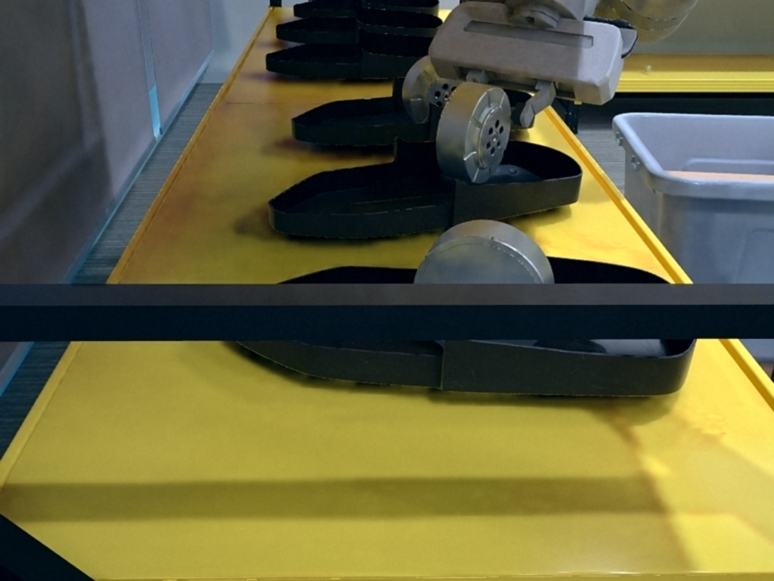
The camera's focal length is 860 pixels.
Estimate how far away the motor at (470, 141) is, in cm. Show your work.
True span ≈ 9.2 cm
Opposite edges: (461, 180), (485, 84)
Apparent span = √((485 - 461)² + (180 - 84)²) = 99 px
Distance from the camera = focal length · true span / apparent span = 860 · 9.2 / 99 = 79.9 cm
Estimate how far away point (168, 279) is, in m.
0.719
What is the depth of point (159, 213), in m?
0.852
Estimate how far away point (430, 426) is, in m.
0.537
